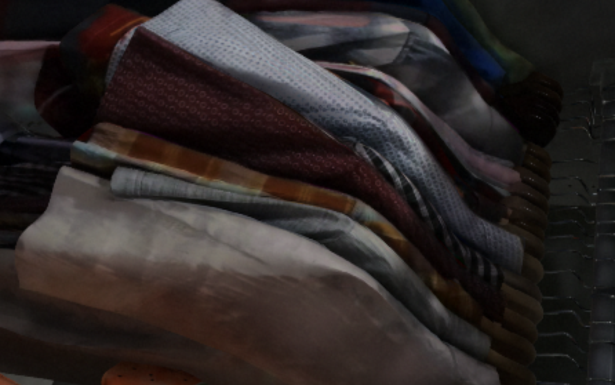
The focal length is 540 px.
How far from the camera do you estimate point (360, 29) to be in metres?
0.525

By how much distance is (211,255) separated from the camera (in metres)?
0.416

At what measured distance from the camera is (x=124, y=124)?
0.474m

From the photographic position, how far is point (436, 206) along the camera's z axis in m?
0.518

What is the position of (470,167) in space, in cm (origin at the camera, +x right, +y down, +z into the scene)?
(16.9, -2.0, 59.6)

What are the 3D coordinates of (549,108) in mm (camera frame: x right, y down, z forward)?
(278, -90, 678)

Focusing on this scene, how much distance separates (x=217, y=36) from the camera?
19.11 inches

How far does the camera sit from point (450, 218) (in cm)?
52.8

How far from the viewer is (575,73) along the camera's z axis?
0.728 metres

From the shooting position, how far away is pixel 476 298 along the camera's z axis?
0.512m

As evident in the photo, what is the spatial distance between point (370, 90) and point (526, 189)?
222 mm

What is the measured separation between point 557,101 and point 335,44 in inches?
12.16

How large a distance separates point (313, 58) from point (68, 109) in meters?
0.263
